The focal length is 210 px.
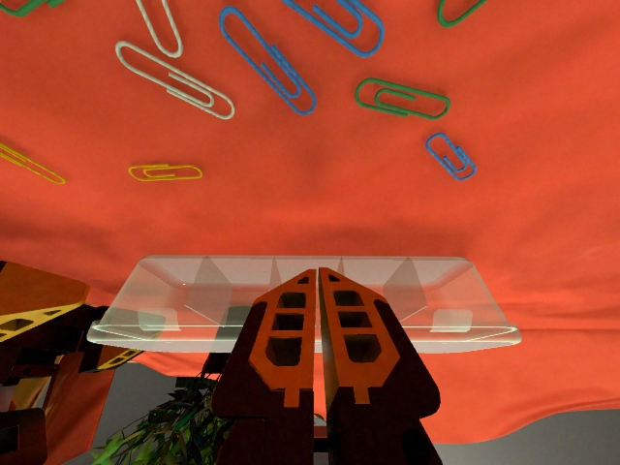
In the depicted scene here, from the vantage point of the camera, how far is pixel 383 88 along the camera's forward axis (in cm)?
6.9

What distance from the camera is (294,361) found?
8.5 cm

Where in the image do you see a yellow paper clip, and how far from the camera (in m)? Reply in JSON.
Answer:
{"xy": [168, 178], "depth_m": 0.102}

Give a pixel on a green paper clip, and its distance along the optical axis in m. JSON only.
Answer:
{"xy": [402, 87], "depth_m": 0.068}

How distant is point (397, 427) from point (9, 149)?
0.172 meters

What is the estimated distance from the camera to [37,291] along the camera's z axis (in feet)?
0.414

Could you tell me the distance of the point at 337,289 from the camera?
9.1 cm

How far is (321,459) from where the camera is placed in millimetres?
102

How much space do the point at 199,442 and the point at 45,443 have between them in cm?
11.8

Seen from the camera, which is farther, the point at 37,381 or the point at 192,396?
the point at 37,381

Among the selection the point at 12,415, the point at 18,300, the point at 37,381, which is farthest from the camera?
the point at 37,381

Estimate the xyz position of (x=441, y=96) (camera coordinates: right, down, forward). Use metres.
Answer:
(0.045, -0.046, 0.071)

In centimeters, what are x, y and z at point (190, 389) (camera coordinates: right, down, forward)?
(-14.2, 18.7, 24.6)

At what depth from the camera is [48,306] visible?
12.6 centimetres

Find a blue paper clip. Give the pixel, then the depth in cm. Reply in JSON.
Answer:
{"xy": [449, 142], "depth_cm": 8.5}

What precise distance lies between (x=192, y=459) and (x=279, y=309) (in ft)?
0.823

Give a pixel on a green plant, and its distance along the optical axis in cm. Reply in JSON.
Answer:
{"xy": [202, 446], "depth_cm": 21.3}

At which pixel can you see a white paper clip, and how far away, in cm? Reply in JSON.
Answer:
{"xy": [181, 79], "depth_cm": 6.7}

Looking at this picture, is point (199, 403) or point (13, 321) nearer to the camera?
point (13, 321)

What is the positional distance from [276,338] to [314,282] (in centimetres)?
3.3

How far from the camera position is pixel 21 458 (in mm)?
139

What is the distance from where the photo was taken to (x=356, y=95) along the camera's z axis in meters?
0.070
